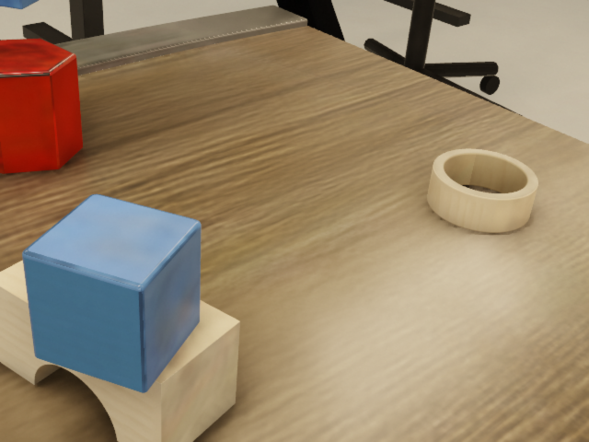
From where the picture was taken, the blue cube at x=84, y=298 is about 17.2 centimeters away.
Point x=115, y=218 lies at a distance from point x=12, y=142 of about 14.4 centimeters.
Measured point to point, the blue cube at x=84, y=298 and the wooden ring at x=444, y=202 are 17.2 centimeters apart.
